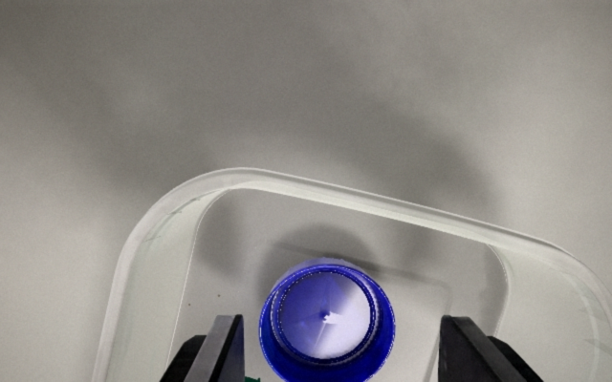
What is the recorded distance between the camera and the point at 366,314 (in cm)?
14.8

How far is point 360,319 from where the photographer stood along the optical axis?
0.485 feet

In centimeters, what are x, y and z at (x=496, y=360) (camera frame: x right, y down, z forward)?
(3.9, 3.5, 9.2)

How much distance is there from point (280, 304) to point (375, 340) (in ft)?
0.11

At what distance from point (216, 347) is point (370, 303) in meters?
0.06

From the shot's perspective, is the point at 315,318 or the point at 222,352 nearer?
the point at 222,352

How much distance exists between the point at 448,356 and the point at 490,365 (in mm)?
23

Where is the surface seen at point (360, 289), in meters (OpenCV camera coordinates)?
(0.018, 0.032, 0.147)

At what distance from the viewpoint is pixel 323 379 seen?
145 millimetres

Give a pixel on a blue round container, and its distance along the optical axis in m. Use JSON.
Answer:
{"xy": [310, 339], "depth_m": 0.149}

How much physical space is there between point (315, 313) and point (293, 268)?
1.8 cm

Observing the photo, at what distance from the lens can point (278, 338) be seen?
148 millimetres

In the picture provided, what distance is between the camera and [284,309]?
0.483 ft

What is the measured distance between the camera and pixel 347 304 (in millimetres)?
147

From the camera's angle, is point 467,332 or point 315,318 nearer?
point 467,332

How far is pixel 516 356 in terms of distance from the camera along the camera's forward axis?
0.336ft

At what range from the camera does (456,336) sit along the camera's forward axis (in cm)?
10.6
